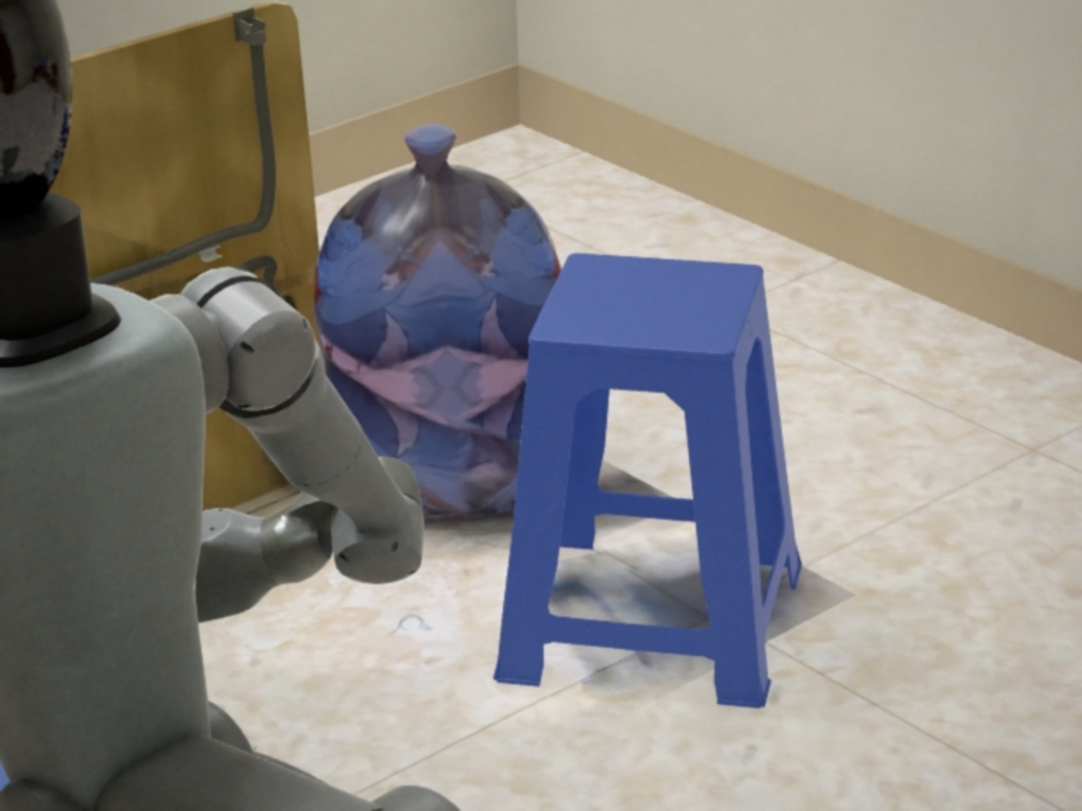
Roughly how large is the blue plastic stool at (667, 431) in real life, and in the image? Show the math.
Real size ≈ 46.0 cm
Opposite edges: (644, 651), (685, 260)
Apparent size = sqrt((685 - 644)^2 + (651 - 260)^2) = 393 px
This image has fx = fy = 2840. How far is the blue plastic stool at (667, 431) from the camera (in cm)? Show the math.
Depth = focal length * real size / apparent size = 2840 * 46.0 / 393 = 332.4 cm
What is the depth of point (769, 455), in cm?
349.0
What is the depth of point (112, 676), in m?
2.438
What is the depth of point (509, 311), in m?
3.571
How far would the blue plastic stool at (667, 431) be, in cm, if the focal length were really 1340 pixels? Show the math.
Depth = focal length * real size / apparent size = 1340 * 46.0 / 393 = 156.8 cm
